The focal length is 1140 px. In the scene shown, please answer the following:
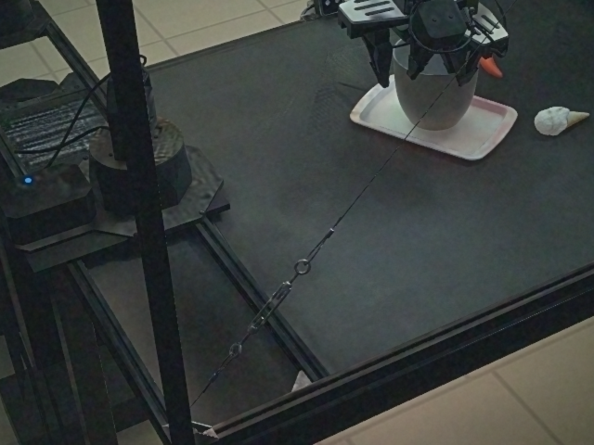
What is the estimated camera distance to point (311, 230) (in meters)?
1.501

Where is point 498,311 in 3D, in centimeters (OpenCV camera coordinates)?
(24.0, 10.6, 134.4)

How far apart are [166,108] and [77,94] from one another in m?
0.151

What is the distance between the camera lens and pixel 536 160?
1.600 metres

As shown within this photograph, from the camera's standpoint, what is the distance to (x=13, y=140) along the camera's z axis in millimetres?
1684

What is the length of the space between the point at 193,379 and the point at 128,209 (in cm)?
28.7

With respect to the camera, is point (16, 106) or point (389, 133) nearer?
point (389, 133)

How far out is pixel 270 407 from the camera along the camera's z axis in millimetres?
1249

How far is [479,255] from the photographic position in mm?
1451

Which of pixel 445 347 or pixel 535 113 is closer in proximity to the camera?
pixel 445 347

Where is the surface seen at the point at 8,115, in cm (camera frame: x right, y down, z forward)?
(-43.8, -16.3, 173.5)

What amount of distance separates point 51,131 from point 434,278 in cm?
64.0

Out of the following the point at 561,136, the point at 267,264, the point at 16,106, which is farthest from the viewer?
the point at 16,106

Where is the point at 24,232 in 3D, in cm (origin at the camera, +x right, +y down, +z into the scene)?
(-34.4, 1.2, 144.1)

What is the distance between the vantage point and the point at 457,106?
63.07 inches

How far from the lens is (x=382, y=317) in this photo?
1.371 meters

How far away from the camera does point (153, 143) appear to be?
1492mm

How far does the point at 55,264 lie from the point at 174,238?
161 millimetres

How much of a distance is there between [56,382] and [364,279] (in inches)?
39.60

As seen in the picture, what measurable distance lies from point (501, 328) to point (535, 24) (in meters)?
0.721

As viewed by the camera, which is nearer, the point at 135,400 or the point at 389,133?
the point at 389,133

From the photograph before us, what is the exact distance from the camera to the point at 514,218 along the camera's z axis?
1505 millimetres

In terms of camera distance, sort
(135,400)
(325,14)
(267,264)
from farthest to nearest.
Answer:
(135,400), (325,14), (267,264)
